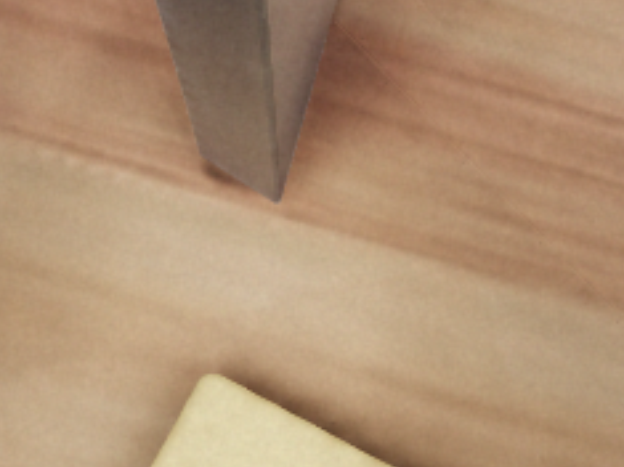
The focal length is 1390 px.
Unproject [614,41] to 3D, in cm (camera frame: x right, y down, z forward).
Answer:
(4.4, -2.8, 19.9)

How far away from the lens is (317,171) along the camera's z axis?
0.646 ft

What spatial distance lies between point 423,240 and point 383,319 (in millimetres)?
13

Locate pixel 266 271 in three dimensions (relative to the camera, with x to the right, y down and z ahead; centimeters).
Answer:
(-0.6, 0.5, 19.5)

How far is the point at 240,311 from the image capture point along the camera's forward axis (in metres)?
0.19

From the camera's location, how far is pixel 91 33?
0.658 feet

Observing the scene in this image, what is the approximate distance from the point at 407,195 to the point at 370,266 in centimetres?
1.2

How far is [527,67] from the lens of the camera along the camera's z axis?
199mm

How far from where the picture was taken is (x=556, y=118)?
0.20 m

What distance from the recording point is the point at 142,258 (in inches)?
7.69

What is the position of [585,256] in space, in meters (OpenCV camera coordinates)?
(0.039, 0.003, 0.194)

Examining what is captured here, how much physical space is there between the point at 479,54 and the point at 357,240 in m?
0.03

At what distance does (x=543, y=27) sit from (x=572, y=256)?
3.3cm

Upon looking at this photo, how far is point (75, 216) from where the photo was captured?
0.644 ft

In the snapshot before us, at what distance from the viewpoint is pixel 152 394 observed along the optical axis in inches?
7.56

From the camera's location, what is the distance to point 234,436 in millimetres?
184

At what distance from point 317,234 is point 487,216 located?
0.02 meters
